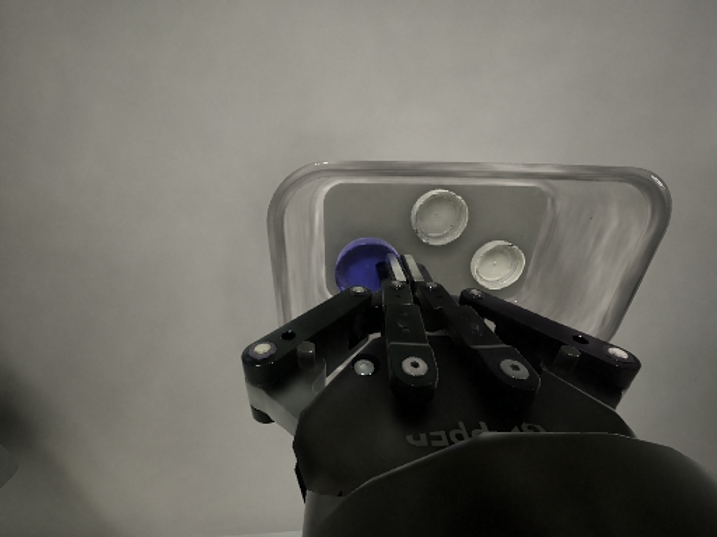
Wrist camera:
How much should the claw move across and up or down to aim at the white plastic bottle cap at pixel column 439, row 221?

You'd go 2.7 centimetres right and 2.6 centimetres up.

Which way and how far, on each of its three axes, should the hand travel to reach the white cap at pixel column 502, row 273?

The fingertips need to go 7.4 centimetres right, 1.0 centimetres down and 1.2 centimetres forward.

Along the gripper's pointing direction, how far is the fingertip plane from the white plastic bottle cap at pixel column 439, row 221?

Still 1.2 centimetres.

